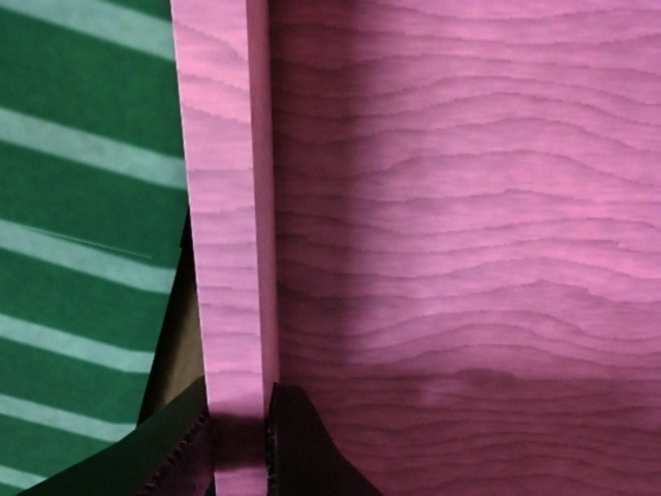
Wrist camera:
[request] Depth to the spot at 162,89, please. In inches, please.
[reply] 4 in
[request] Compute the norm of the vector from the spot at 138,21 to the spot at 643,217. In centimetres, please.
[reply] 11 cm
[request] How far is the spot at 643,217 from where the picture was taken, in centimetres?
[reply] 10 cm
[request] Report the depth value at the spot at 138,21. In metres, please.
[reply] 0.09 m
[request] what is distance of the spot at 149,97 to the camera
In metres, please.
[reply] 0.10 m
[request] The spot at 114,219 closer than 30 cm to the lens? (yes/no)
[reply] yes
